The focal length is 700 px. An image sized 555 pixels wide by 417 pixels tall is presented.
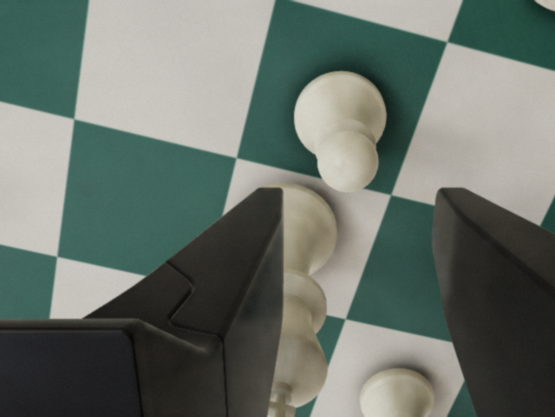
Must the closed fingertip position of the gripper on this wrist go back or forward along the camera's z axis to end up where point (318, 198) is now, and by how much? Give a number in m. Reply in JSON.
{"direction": "forward", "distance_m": 0.051}

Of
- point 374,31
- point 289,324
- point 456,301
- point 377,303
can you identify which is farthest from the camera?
point 377,303

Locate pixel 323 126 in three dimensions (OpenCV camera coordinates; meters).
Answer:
(0.010, -0.017, 0.144)

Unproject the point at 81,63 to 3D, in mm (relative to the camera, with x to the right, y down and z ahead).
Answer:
(-43, -32, 155)

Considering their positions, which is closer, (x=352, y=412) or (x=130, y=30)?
(x=130, y=30)

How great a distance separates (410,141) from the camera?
6.38 inches

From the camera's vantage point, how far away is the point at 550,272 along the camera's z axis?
75 millimetres

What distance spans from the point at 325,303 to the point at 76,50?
77 mm

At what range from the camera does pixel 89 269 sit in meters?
0.180

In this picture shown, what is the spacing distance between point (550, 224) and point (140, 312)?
0.133m

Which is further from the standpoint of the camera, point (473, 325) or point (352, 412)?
point (352, 412)

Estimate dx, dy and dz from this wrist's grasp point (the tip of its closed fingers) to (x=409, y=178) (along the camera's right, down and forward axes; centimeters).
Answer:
(1.9, -0.9, 5.3)

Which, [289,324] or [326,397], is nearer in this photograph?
[289,324]

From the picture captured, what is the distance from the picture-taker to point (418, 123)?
160 mm

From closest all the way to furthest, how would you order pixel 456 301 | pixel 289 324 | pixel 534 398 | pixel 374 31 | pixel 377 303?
pixel 534 398 < pixel 456 301 < pixel 289 324 < pixel 374 31 < pixel 377 303

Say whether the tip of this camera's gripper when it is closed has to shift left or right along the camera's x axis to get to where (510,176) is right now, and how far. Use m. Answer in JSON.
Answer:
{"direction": "right", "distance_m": 0.043}

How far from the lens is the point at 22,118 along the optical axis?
16.1 centimetres

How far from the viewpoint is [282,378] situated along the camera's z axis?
0.119m

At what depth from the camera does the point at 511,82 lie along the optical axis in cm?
15.5

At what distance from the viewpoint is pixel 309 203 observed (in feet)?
0.533

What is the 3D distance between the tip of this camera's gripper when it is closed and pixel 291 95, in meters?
0.053

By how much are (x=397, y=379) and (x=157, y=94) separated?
0.321ft

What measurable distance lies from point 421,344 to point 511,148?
6.0cm

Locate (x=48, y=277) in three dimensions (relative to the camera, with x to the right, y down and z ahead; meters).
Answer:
(-0.059, 0.018, 0.181)

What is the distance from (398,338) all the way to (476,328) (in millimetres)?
99

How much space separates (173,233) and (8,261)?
0.143 ft

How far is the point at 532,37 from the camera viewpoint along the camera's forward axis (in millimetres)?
150
